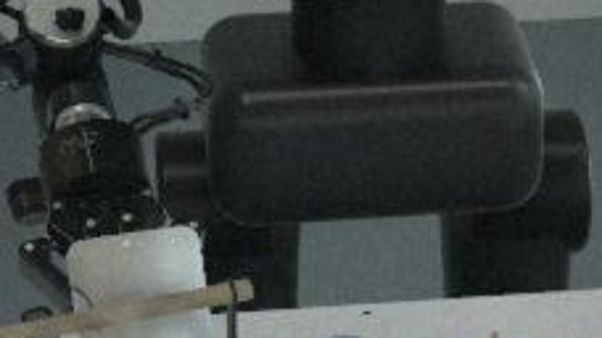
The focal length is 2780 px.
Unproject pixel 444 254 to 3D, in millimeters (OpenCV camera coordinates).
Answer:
(121, 72, 2324)

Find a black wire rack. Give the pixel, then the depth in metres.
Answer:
(38,323), 1.733 metres

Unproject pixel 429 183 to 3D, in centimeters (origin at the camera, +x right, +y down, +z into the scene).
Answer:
(10.2, 1.2, 220.8)

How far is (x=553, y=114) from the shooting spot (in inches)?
90.01

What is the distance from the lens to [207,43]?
2.268m

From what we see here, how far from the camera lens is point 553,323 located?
207.2 centimetres

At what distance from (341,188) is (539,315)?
0.212 m

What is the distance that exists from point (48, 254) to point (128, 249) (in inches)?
5.22

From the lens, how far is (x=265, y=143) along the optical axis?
2176mm

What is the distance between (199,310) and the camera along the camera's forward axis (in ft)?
5.907

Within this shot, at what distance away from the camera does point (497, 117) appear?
2184 millimetres

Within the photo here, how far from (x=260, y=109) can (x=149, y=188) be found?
0.814ft

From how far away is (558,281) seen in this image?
7.546 ft

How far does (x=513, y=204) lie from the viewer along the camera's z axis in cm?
223.4
